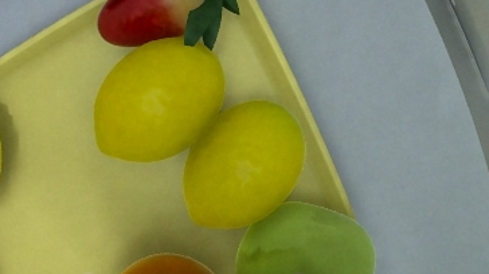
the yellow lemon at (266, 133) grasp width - 5.4 centimetres
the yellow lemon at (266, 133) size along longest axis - 7.8 centimetres
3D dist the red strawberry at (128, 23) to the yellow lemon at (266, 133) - 9.0 centimetres
